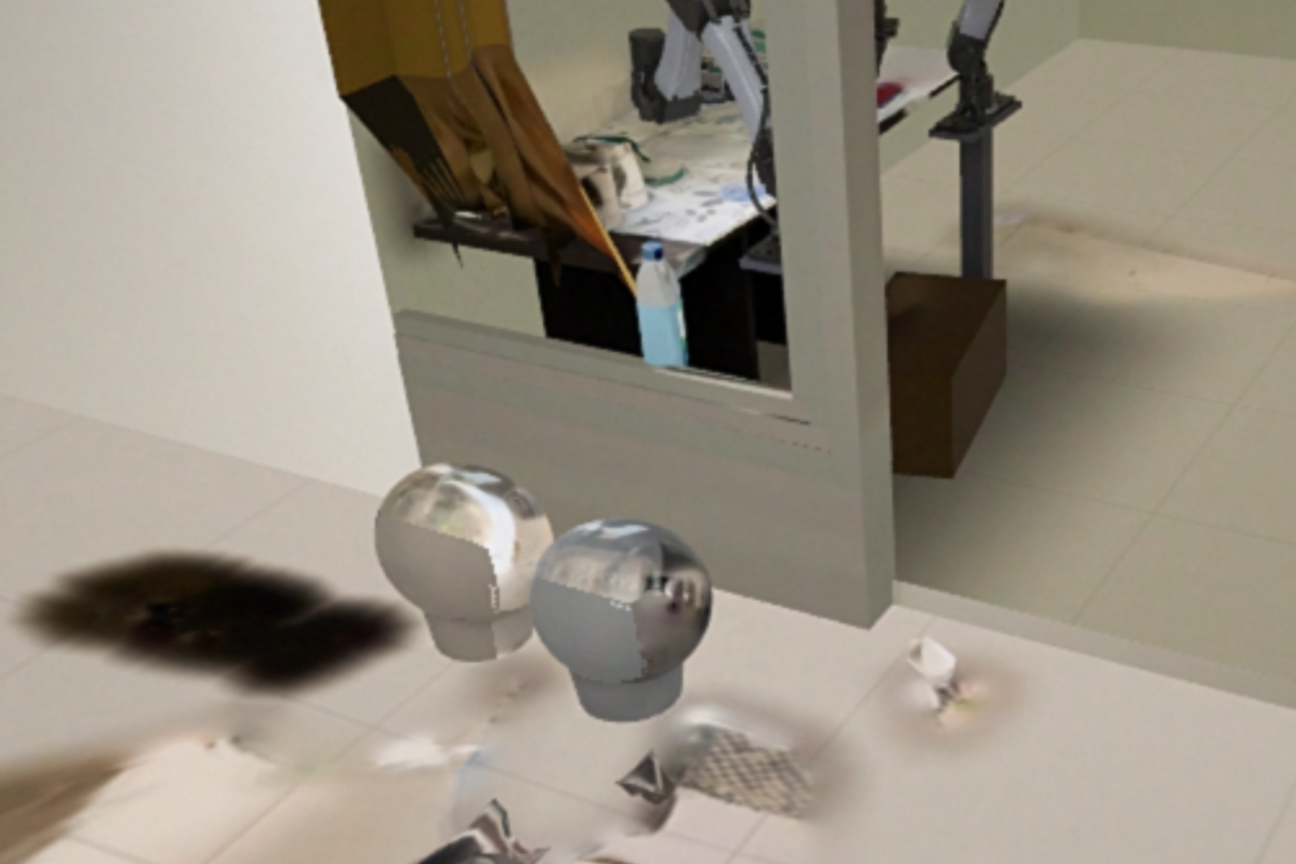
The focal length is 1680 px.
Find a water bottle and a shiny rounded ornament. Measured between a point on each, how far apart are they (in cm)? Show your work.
Water bottle: at (671, 345), depth ≈ 247.9 cm
Shiny rounded ornament: at (472, 580), depth ≈ 237.2 cm
Gap across the image ≈ 43.9 cm
Depth gap = 247.9 − 237.2 = 10.7 cm
Distance = √(gap across the image² + depth gap²) = √(43.9² + 10.7²) = 45.2 cm
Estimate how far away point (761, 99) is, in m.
2.46
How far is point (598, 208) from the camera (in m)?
2.60
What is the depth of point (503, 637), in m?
2.49
